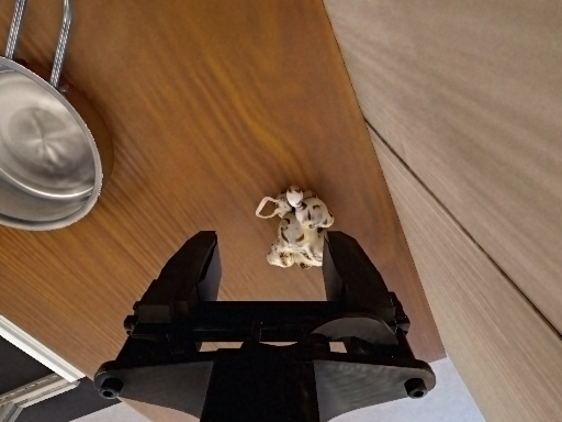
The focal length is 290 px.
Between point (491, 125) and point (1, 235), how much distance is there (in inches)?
11.80

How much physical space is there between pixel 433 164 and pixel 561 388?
3.19 inches

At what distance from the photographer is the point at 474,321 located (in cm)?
14.9

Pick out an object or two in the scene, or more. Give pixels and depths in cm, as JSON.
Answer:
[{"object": "spotted white toy", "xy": [300, 224], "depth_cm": 18.3}, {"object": "silver metal pot", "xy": [47, 155], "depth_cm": 18.7}]

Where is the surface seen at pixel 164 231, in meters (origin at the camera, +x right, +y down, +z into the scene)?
(-0.089, 0.015, 0.219)

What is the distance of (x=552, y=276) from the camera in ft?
0.23

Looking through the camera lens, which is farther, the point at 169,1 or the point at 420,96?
the point at 169,1

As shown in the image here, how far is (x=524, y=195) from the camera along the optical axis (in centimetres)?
6.6

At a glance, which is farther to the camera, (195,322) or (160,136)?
(160,136)

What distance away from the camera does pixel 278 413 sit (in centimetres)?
6.8

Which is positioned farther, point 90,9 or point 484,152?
point 90,9

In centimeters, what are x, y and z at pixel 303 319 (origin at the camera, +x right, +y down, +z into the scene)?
(0.8, 3.8, 10.0)

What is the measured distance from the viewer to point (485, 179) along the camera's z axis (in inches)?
3.08

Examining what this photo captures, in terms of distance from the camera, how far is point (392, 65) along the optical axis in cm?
10.5

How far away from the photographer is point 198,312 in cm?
10.6

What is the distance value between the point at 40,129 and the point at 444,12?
219mm

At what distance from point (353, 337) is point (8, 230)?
256 millimetres

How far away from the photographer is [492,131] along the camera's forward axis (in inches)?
2.61
